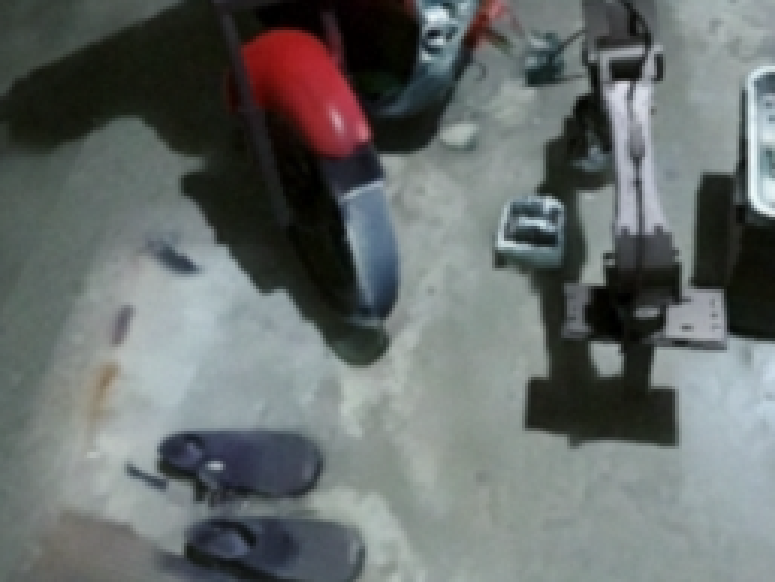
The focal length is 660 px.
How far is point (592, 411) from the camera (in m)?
1.146
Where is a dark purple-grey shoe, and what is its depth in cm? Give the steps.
Pixel: (245, 547)
Edges: (184, 537), (364, 559)
Span in the image = √((364 - 184)² + (559 - 537)²) = 181 px
Actual span ≈ 31.7 cm
Depth = focal length · actual span / span in the image = 660 · 31.7 / 181 = 115.6 cm
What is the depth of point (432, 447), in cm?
118.2
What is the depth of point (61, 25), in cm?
217.9
